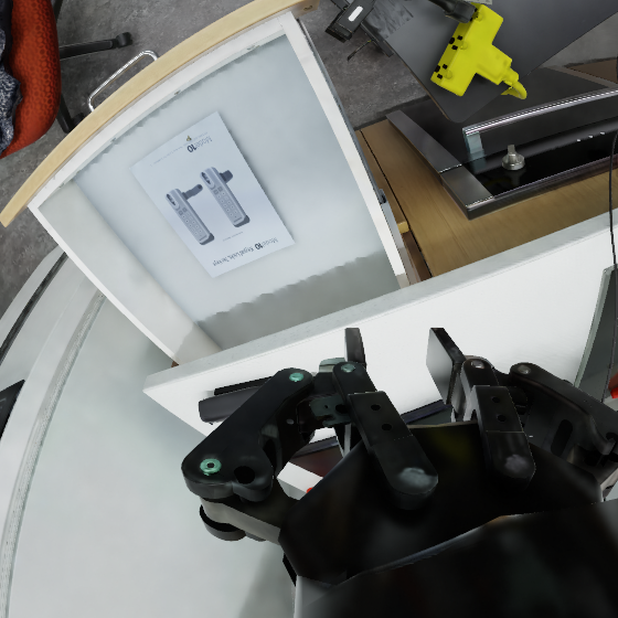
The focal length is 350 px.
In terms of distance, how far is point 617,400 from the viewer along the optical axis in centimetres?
61.9

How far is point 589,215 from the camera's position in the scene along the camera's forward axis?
34.5 cm

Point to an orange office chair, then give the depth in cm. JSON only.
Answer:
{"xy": [32, 120], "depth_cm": 51.9}

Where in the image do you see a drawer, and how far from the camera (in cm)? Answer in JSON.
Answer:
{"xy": [283, 117], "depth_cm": 37.2}

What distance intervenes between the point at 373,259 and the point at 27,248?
1707 millimetres

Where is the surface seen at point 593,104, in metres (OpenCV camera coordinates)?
(0.588, -0.423, 0.454)

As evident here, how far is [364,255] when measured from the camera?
20.36 inches

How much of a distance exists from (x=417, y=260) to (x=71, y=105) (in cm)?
128.7

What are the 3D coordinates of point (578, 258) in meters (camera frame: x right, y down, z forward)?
(0.324, -0.057, 0.325)

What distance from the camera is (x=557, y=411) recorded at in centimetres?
9.3

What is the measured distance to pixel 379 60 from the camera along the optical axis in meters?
0.859

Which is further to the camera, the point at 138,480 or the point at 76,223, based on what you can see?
the point at 138,480

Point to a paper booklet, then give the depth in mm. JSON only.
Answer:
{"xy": [214, 176], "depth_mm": 421}

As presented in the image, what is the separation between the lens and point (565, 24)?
9.18 inches

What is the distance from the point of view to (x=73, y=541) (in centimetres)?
32.5

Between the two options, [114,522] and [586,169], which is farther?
[114,522]

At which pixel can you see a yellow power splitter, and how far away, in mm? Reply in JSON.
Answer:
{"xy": [458, 64], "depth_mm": 270}

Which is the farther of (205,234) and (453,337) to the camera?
(205,234)

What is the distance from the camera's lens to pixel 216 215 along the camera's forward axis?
464 millimetres

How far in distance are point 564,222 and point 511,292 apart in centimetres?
13.7

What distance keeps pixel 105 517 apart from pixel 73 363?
9.47 inches
